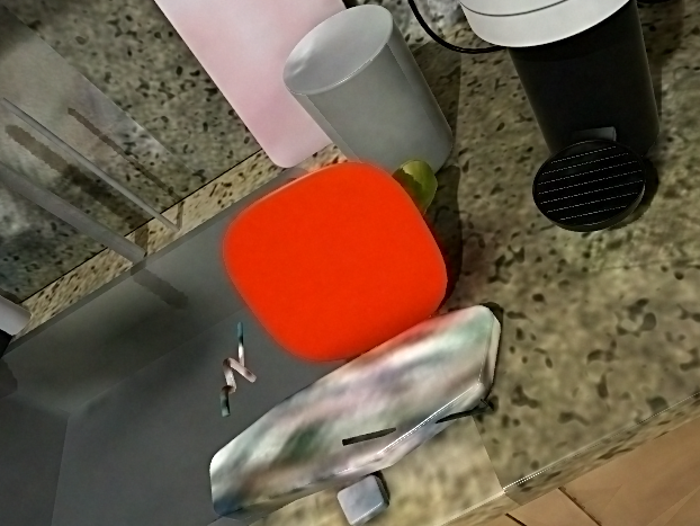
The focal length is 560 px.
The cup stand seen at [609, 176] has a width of 3.7 inches.
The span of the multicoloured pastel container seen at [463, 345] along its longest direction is 11.4 inches.
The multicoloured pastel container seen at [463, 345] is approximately 3.8 inches in width.
